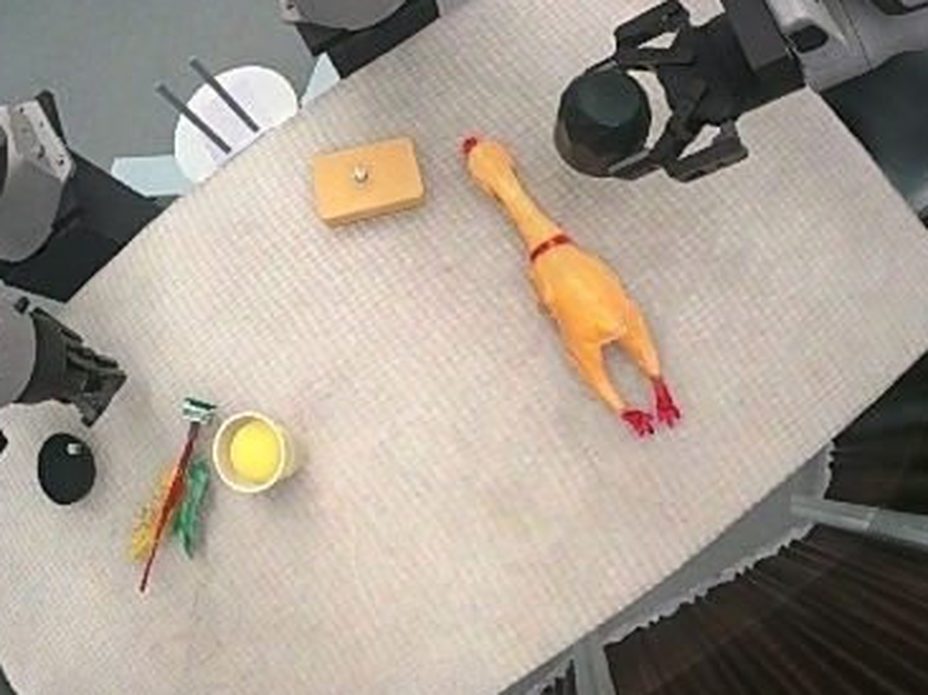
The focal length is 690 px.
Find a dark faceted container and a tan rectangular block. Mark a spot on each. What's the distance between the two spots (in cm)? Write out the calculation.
Dark faceted container: pixel (589, 125), depth ≈ 47.5 cm
Tan rectangular block: pixel (341, 201), depth ≈ 66.2 cm
Offset across the image ≈ 22.1 cm
Depth offset = 66.2 - 47.5 = 18.7 cm
Distance = √(offset across the image² + depth offset²) = √(22.1² + 18.7²) = 28.9 cm
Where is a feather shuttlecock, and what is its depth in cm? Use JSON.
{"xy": [153, 526], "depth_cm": 66.1}
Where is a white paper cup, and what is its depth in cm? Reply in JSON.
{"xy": [224, 450], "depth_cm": 61.0}
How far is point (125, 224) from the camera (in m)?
0.856
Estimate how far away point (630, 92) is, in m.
0.474
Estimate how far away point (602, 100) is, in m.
0.473
